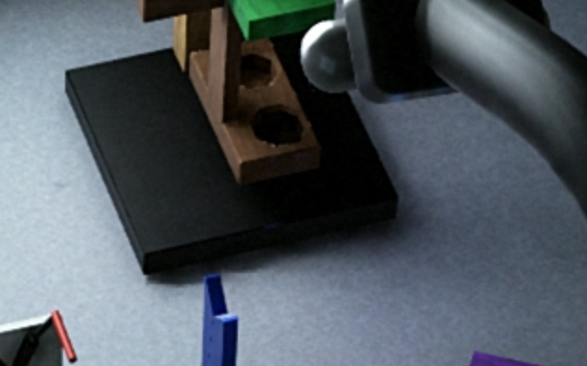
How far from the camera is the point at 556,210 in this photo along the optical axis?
7.427 ft

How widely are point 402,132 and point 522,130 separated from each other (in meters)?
0.808

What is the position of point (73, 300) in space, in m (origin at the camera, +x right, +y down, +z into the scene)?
(-0.105, 0.056, 2.212)

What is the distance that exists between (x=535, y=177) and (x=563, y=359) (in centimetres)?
11.8

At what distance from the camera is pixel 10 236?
2.238 m

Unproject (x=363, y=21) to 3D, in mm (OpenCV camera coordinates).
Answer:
(24, -55, 1571)

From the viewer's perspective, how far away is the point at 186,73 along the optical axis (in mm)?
2294

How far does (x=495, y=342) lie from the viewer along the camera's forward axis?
2204 millimetres

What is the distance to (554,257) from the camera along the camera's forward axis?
2.243 m

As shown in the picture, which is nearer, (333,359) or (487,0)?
(487,0)

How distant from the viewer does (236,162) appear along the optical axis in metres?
2.213

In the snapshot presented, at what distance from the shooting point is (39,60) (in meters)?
2.320

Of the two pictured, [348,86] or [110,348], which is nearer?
[348,86]

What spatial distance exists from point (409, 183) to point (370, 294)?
77mm

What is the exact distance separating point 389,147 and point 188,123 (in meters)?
0.101

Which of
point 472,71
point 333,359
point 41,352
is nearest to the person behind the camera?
point 472,71

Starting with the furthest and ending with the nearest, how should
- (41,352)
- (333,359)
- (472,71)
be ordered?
(333,359), (41,352), (472,71)

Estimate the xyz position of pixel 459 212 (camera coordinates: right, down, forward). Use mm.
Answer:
(81, 15, 2260)

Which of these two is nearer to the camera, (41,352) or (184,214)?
(41,352)

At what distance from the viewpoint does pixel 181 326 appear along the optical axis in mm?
2203

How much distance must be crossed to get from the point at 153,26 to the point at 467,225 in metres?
0.203

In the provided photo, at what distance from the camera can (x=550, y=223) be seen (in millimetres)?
2258

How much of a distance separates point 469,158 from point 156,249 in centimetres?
17.4
